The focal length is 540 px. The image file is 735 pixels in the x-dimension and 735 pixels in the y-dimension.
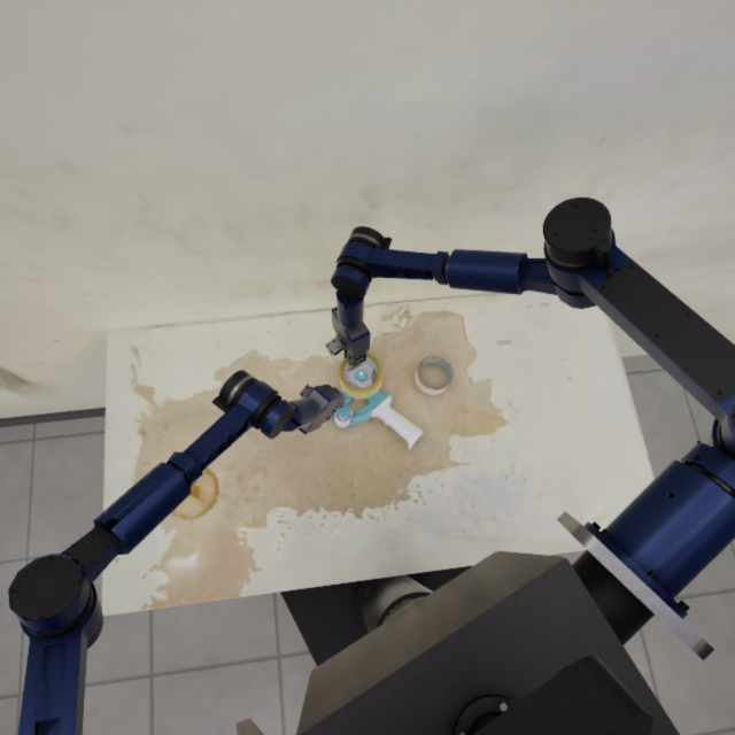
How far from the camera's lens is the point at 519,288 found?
0.769m

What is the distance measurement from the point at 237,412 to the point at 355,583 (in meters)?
0.850

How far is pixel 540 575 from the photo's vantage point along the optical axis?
1.654 feet

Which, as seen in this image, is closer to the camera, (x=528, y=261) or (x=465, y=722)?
(x=465, y=722)

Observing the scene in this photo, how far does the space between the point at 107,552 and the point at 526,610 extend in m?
0.475

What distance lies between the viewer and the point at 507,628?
1.605 feet

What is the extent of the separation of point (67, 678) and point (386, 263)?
67.6 cm

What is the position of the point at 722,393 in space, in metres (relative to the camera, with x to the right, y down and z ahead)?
(0.357, 0.026, 0.542)

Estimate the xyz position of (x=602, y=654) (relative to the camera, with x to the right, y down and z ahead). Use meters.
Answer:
(0.212, 0.258, 0.486)

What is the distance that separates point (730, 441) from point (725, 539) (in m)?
0.104

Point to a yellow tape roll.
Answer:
(374,361)

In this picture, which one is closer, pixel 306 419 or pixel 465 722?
pixel 465 722

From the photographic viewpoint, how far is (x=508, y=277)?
757 millimetres

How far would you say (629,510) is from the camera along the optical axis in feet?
1.977

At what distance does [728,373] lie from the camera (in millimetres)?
546

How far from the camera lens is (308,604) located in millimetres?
1432

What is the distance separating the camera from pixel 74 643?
0.622 meters
